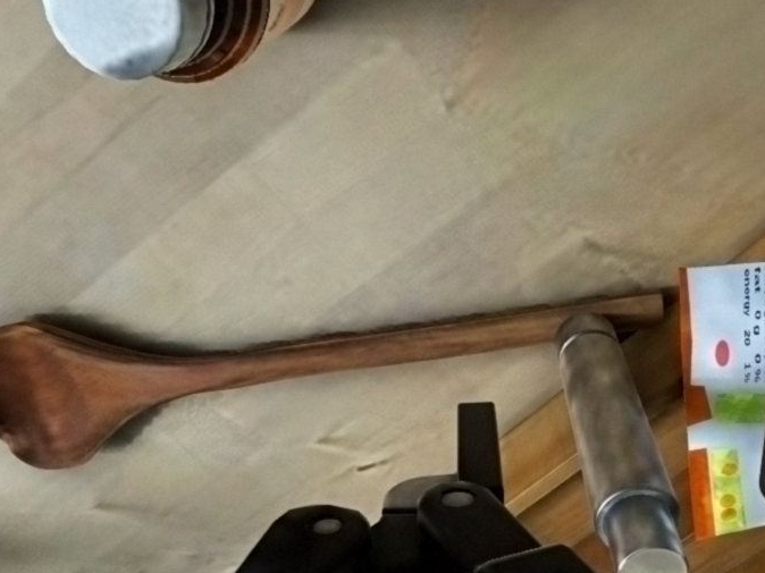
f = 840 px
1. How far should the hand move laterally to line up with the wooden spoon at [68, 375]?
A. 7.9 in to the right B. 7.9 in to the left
B. 7.9 in to the left
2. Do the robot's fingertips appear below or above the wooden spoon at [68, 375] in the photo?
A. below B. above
A. below
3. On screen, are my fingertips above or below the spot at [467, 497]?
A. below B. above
B. above
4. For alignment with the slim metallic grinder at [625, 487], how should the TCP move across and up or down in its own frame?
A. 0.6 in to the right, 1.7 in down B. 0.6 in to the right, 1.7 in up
A. 0.6 in to the right, 1.7 in down
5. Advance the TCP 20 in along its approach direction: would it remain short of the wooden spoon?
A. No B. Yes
A. No
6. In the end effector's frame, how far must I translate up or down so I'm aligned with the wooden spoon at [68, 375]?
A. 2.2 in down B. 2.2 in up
A. 2.2 in down
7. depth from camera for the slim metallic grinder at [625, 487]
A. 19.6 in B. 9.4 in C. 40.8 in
B. 9.4 in
